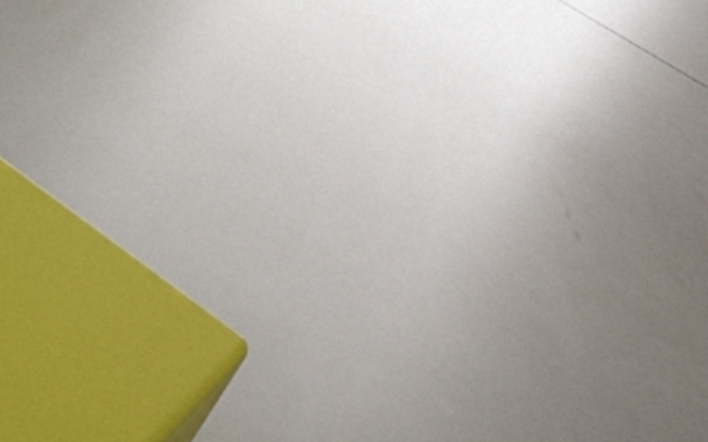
Query: between pixel (558, 428) and pixel (602, 195) which is further from camera
Result: Between pixel (558, 428) and pixel (602, 195), the more distant from the lens is pixel (602, 195).
Query: Judging by depth only, is pixel (588, 396) nearer to the viewer than pixel (679, 144)?
Result: Yep.
Query: which one closer to camera, pixel (467, 192) or pixel (284, 304)?
Result: Of pixel (467, 192) and pixel (284, 304), nearest the camera position is pixel (284, 304).
Query: Would you say pixel (541, 55) lies more than 10 inches from where the camera is?
Result: Yep.
